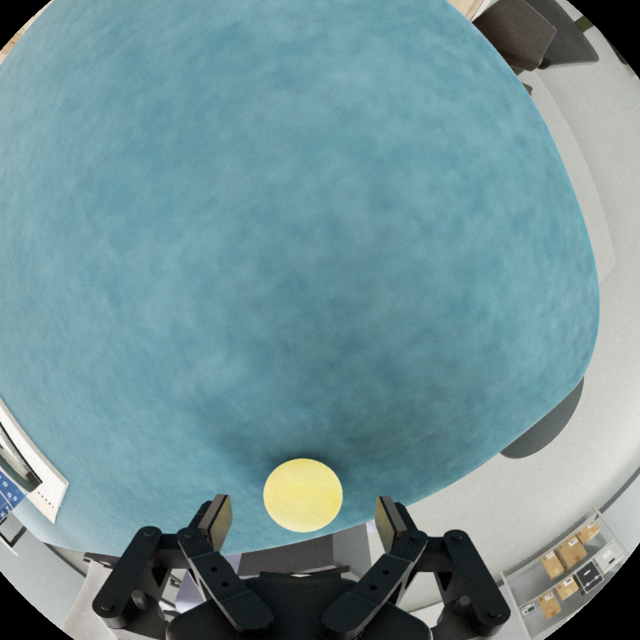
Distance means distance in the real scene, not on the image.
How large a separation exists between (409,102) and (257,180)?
9.9 centimetres

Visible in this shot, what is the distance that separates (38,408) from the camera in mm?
177

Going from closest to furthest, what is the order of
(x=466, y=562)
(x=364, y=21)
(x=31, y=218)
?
(x=466, y=562) < (x=364, y=21) < (x=31, y=218)

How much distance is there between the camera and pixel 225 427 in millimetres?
171

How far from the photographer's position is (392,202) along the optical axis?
0.441 feet

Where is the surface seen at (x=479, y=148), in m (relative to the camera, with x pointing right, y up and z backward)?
(0.096, 0.100, -0.124)

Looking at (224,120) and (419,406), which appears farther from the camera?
(419,406)

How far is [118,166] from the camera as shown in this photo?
0.124 m

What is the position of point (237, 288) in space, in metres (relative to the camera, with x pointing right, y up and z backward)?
(-0.045, 0.017, -0.146)

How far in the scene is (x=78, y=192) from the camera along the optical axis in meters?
0.127

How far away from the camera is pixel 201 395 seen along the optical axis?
0.538 ft

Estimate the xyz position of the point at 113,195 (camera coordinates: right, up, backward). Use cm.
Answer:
(-13.0, 7.8, -12.9)

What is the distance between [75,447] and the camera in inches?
7.36

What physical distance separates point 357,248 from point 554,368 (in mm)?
183

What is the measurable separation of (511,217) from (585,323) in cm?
11.9

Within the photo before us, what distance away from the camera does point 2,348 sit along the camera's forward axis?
160 mm

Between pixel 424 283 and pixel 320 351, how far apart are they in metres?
0.069

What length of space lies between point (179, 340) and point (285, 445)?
0.097 m

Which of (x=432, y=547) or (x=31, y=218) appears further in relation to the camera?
(x=31, y=218)

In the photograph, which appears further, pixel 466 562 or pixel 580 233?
pixel 580 233

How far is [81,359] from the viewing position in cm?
15.9

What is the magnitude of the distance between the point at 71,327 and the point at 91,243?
0.230 ft

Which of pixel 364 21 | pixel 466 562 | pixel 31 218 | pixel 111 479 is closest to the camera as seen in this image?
pixel 466 562
